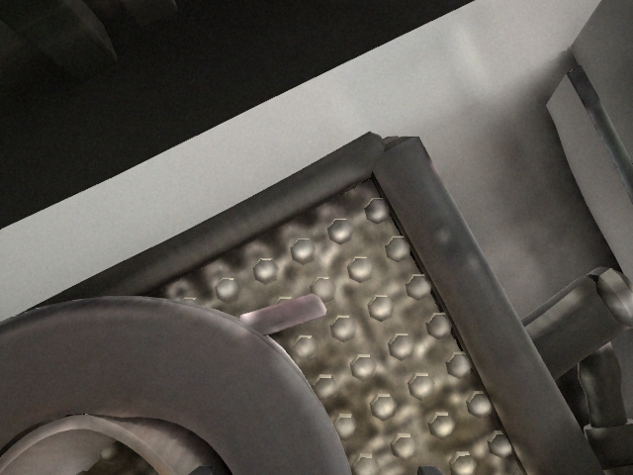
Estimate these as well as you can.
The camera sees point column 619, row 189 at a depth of 12.5 centimetres.
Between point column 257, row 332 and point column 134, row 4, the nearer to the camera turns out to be point column 257, row 332.
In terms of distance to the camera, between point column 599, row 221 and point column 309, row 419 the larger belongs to point column 599, row 221.
